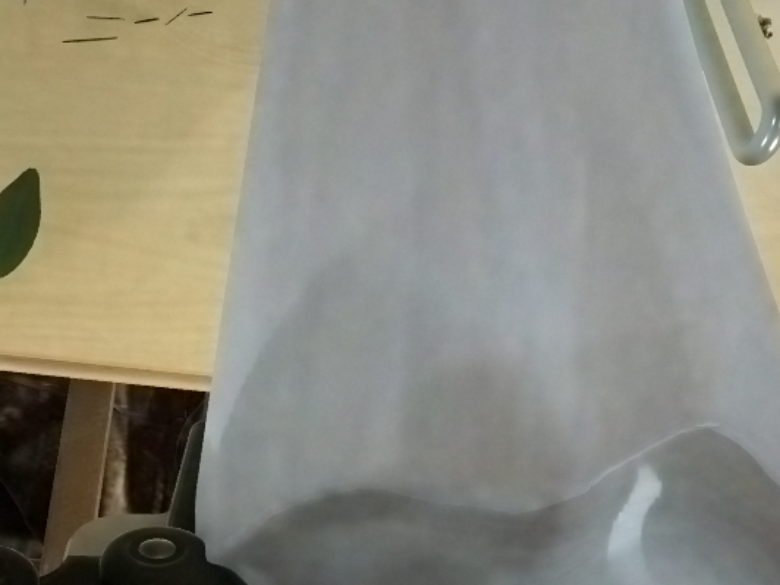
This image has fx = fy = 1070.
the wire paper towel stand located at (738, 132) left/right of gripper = right
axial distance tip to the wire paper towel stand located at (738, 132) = 61 mm
